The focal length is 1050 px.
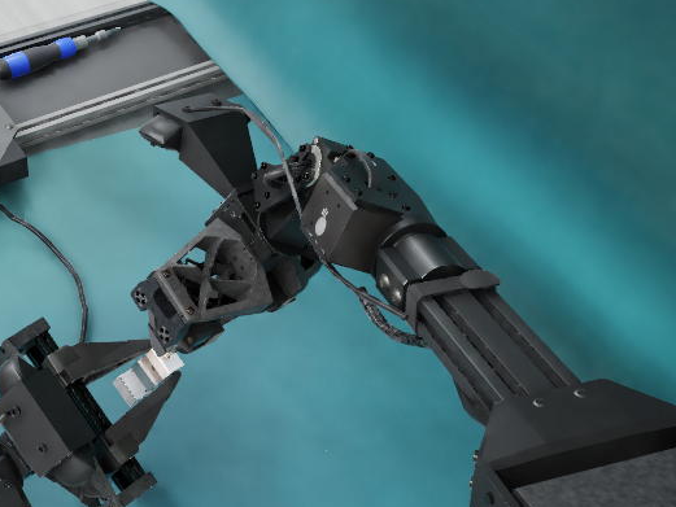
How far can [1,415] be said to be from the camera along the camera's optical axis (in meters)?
0.651

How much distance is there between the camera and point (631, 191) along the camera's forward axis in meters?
0.855

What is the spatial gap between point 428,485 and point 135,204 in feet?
1.382

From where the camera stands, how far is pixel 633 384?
93.1cm

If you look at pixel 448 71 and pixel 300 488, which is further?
pixel 448 71

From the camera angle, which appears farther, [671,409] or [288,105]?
[288,105]

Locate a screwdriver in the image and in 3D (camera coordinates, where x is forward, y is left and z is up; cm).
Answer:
[7, 70], at (118.1, 38.3, 21.2)

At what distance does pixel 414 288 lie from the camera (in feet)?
1.729

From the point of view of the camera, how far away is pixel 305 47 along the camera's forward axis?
1.143 m

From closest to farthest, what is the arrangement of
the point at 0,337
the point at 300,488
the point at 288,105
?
the point at 300,488, the point at 0,337, the point at 288,105

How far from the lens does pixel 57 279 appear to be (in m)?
1.006

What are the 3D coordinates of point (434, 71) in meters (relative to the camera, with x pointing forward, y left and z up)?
(0.991, -0.090, 0.172)

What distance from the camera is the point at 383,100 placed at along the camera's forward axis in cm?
106.9

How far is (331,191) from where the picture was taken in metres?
0.571

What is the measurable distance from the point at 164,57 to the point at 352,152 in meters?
0.721

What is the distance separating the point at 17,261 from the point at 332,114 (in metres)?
0.370

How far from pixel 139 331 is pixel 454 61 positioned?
38.5 cm

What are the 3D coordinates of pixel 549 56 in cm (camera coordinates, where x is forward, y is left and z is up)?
(86.8, -17.3, 16.2)
